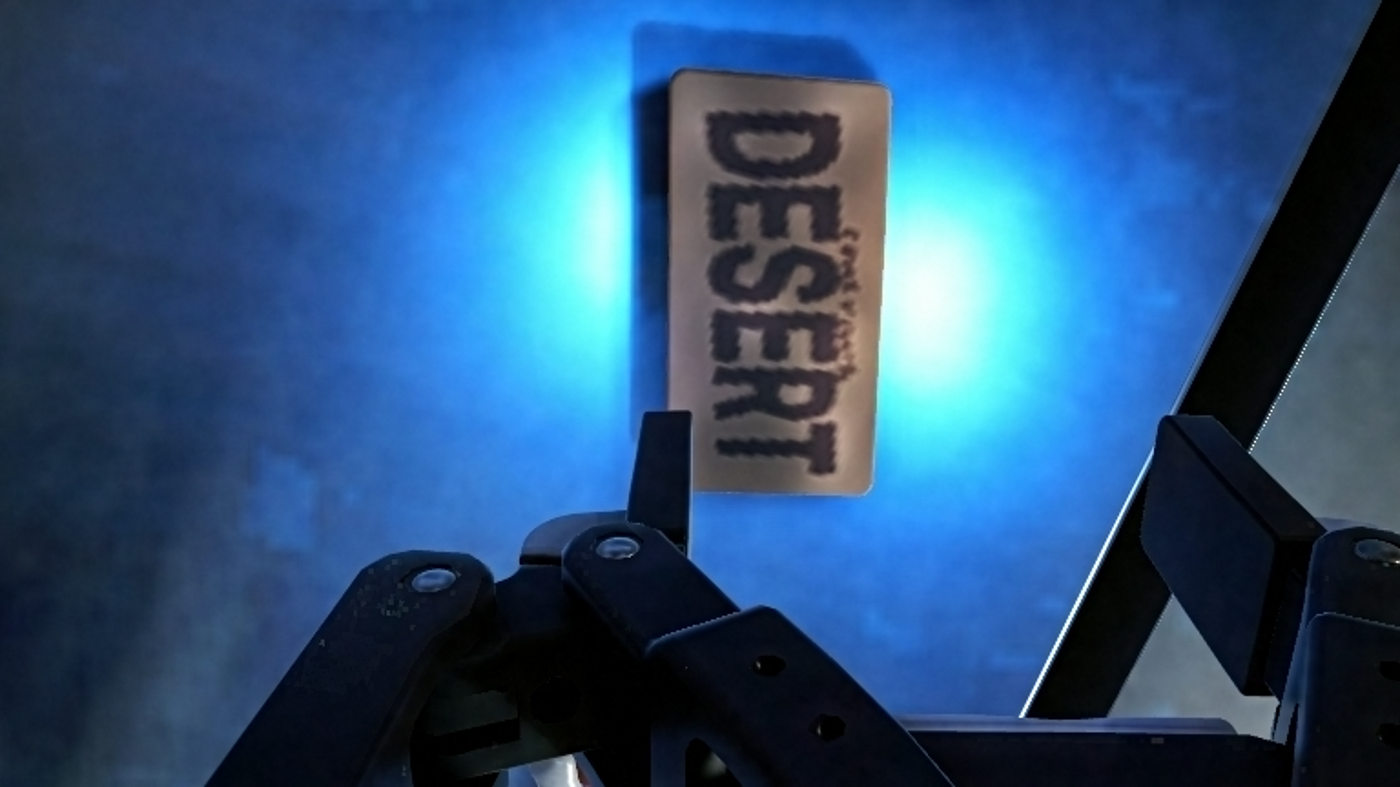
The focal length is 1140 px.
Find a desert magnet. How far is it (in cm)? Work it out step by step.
Position in the image: (741, 339)
Opposite edges: (769, 493), (781, 75)
Size in pixels = √((781 − 769)² + (493 − 75)²) = 418 px
True size ≈ 8.5 cm
Depth = focal length × true size ÷ size in pixels = 1140 × 8.5 ÷ 418 = 23.2 cm
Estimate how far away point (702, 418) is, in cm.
23.4
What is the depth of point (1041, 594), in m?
0.256
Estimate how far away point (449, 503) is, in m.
0.249
